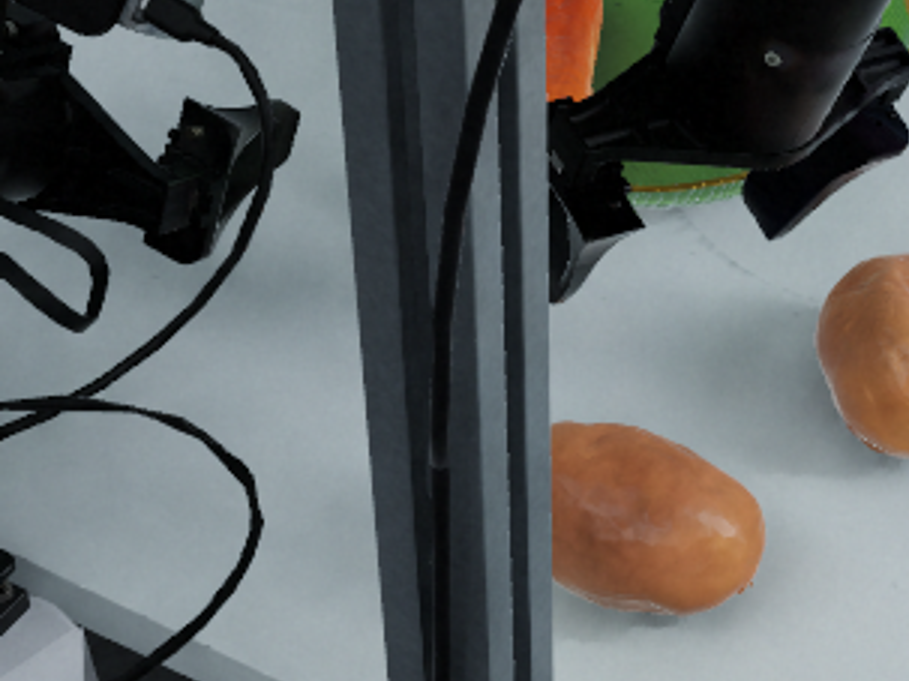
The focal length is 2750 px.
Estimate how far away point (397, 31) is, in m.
0.528
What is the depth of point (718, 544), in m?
0.957
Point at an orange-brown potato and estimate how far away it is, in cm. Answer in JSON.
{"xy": [634, 535], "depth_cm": 95.1}
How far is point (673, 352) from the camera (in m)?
1.083
